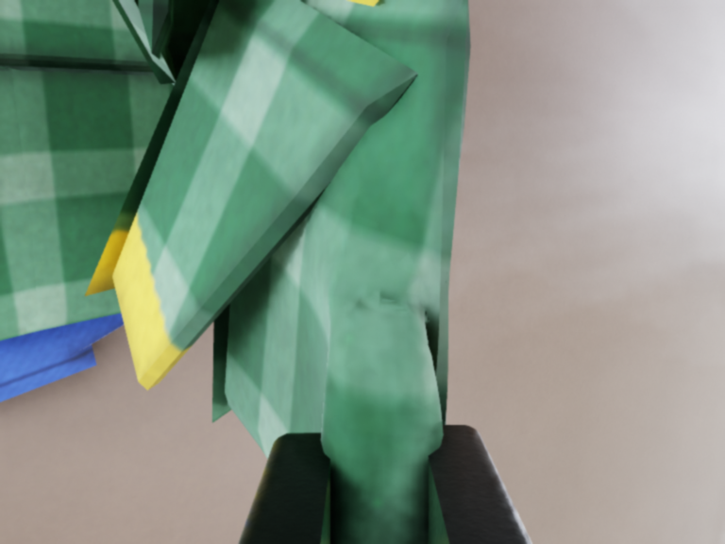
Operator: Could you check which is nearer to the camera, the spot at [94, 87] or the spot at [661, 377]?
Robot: spot at [94, 87]
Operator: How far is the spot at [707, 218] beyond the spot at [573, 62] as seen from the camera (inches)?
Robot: 8.2
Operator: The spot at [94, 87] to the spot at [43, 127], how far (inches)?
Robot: 0.8
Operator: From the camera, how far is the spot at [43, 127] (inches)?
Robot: 7.7
